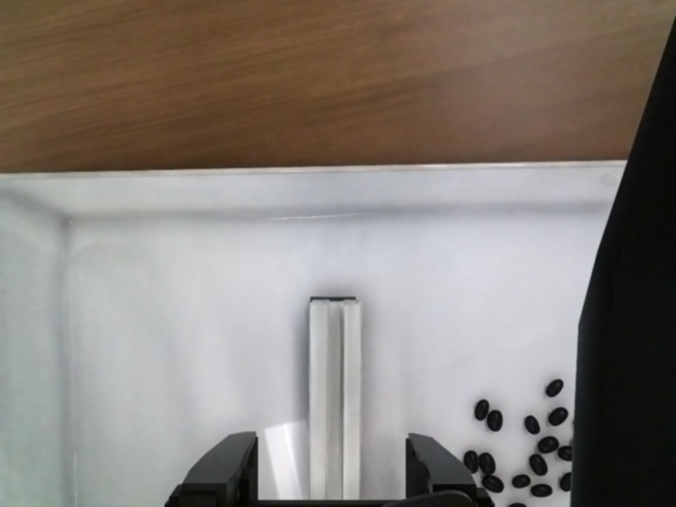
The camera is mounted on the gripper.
A string stretched from the silver aluminium profile bar located at (327,463) to pixel (498,59) would measure 18.0 centimetres.
A string stretched from pixel (615,135) to pixel (19,346) would measure 25.6 centimetres.
A string stretched from pixel (355,89) to pixel (302,7) would measure 4.1 centimetres.
